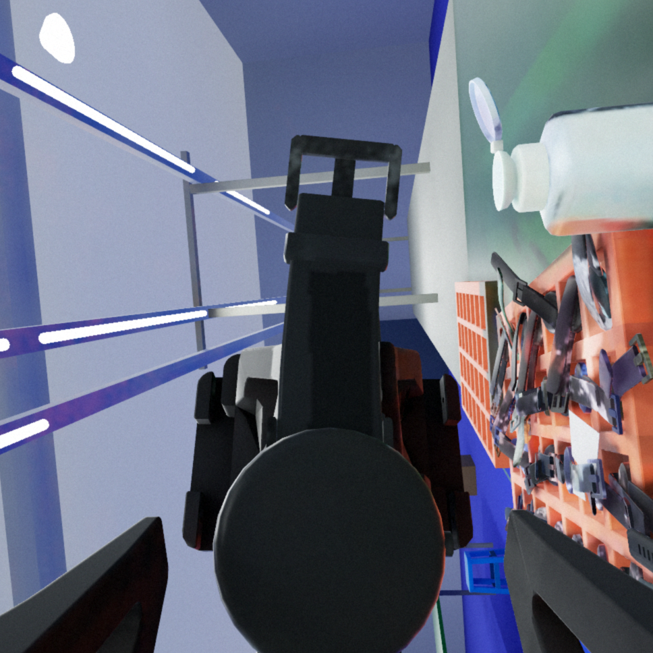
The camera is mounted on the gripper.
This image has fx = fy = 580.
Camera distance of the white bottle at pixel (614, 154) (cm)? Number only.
31.8
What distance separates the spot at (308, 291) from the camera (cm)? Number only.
13.4
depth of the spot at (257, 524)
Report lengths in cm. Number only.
11.2
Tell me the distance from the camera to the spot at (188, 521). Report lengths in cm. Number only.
20.2
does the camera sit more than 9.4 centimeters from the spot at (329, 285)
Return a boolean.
true
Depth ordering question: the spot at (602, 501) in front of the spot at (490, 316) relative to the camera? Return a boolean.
true
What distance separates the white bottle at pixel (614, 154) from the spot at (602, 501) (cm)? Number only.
26.7
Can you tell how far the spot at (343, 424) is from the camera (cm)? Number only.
12.3
